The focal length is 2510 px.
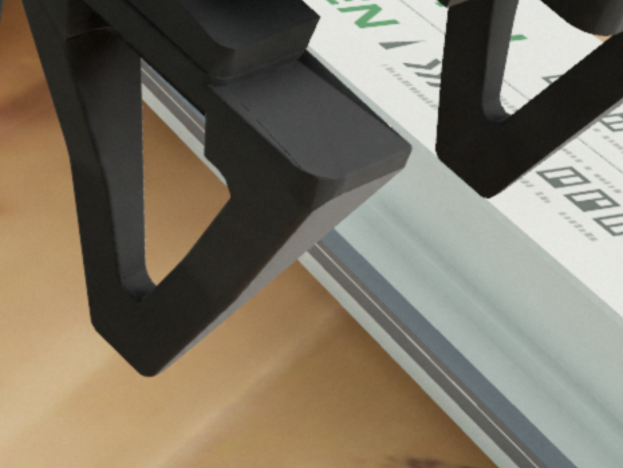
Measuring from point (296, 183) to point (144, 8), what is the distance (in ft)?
0.111

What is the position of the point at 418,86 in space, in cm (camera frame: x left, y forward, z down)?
(-2.7, 63.2, -3.7)

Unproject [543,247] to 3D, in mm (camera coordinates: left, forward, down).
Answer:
(-51, 555, 3)

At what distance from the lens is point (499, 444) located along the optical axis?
539 mm

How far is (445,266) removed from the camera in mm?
595

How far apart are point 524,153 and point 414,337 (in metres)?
0.119

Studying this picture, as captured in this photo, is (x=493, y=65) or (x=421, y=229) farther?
(x=421, y=229)

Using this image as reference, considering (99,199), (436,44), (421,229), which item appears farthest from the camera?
(436,44)

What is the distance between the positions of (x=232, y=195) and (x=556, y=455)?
19.0 cm

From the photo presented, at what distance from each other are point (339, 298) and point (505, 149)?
0.490ft

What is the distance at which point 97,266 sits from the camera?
15.69 inches

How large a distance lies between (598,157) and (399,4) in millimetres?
103

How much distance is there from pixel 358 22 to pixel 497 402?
6.25 inches

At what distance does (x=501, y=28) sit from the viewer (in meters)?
0.459

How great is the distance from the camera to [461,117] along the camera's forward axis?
46.6cm

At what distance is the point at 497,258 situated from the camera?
1.883ft

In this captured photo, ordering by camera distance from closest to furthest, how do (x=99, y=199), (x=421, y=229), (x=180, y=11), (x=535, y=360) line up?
(x=180, y=11) < (x=99, y=199) < (x=535, y=360) < (x=421, y=229)

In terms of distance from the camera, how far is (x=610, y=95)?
44.2 cm

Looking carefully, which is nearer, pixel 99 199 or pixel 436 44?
pixel 99 199

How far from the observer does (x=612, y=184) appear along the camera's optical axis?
1.924 ft

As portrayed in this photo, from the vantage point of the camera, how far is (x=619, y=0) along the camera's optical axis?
0.377 metres

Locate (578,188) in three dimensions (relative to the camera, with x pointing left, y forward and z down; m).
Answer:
(-0.062, 0.583, -0.011)

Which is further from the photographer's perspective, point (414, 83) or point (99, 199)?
point (414, 83)
